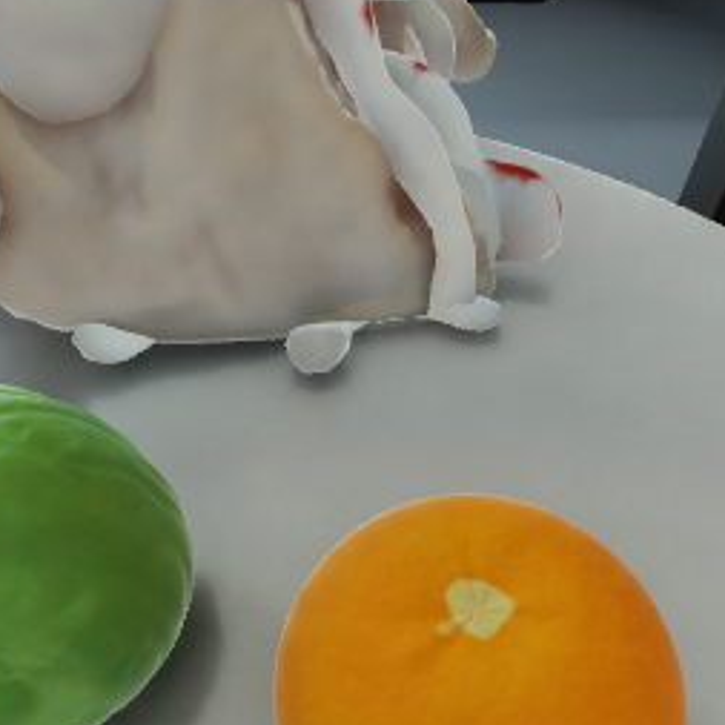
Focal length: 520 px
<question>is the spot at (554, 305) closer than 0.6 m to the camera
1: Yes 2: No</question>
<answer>1</answer>
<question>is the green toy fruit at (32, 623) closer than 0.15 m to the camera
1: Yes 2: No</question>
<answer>1</answer>
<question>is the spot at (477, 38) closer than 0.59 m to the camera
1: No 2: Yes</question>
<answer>2</answer>
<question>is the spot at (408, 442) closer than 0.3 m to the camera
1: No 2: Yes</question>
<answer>2</answer>
